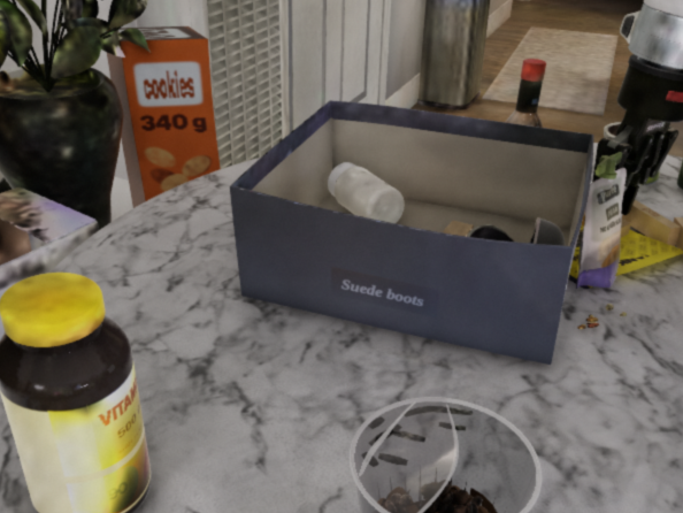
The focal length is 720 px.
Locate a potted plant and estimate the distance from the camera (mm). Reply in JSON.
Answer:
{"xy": [47, 144], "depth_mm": 874}

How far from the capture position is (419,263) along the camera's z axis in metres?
0.611

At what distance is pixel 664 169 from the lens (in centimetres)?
102.5

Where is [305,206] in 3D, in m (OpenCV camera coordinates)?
(-0.031, -0.043, 0.624)

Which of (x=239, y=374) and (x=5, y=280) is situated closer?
(x=239, y=374)

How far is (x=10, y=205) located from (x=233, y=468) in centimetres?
53.5

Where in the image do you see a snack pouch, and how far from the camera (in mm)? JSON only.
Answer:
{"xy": [608, 226], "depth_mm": 718}

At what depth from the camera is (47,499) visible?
1.460ft

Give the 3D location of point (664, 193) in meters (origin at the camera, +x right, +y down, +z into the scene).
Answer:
(0.423, -0.082, 0.953)

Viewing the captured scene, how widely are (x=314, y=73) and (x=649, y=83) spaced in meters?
1.826

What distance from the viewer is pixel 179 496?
1.615 feet

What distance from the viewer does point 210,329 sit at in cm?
66.2

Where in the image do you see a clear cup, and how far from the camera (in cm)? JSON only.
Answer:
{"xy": [467, 438], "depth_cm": 41.0}

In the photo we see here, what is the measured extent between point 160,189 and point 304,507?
2.219 ft

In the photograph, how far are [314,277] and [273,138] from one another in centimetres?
129.7

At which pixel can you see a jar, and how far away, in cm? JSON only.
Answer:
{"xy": [70, 418], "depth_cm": 40.9}

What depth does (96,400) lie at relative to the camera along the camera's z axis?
412mm

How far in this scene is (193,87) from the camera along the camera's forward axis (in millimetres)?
991

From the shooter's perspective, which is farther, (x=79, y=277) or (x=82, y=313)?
(x=79, y=277)

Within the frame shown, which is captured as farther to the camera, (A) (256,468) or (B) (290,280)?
(B) (290,280)

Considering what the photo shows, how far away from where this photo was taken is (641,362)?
2.089 feet
